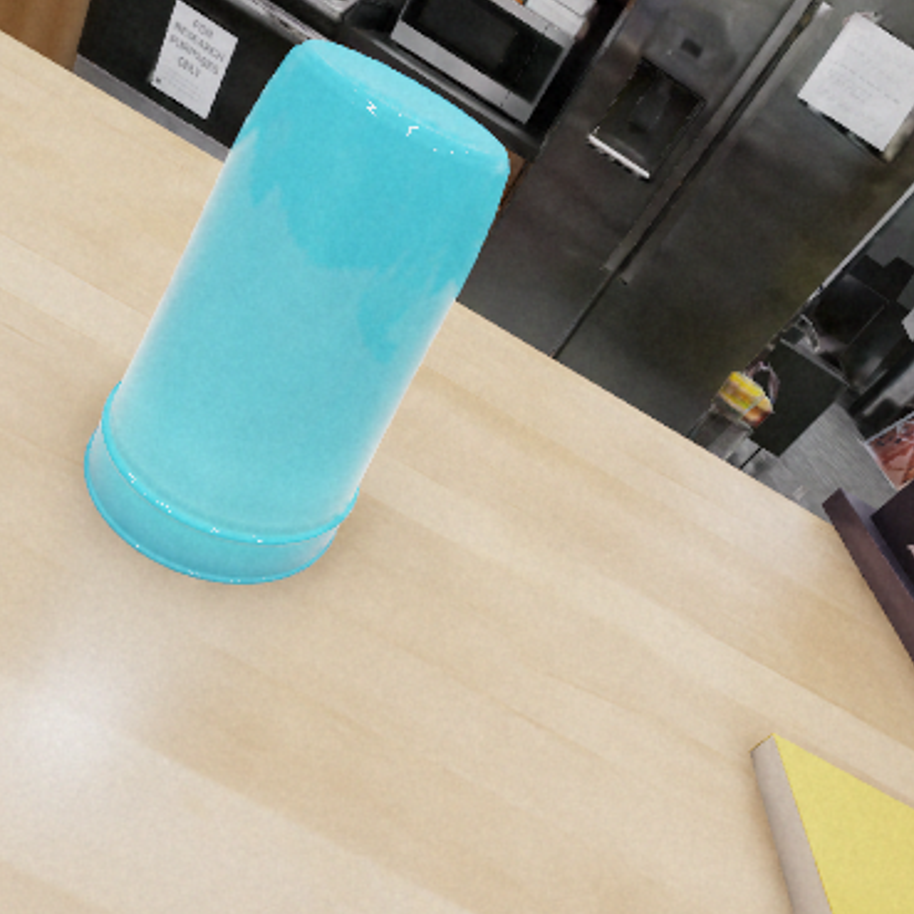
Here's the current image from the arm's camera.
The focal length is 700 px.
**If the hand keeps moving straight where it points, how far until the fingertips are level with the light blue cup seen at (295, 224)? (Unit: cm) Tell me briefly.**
Around 6.9 cm to go.

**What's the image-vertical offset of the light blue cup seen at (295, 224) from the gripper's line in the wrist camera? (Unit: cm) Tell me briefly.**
Should be 7.9 cm up.

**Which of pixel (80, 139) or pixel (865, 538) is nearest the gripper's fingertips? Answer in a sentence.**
Pixel (80, 139) is nearest.

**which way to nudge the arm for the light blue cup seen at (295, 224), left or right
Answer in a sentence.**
I'd say left.

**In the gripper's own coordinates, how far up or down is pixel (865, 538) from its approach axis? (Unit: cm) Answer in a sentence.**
Move 3.8 cm down.

